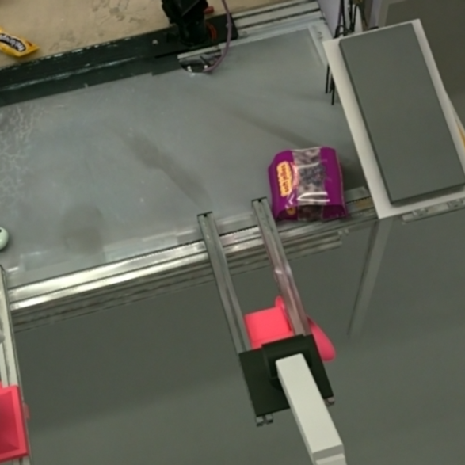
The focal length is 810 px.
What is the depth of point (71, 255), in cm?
160.3
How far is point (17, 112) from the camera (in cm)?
177.0
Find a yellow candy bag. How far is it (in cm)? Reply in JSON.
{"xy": [13, 41], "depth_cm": 183.3}
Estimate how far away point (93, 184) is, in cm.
167.6
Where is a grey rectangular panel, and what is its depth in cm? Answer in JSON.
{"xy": [417, 132], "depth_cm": 129.1}
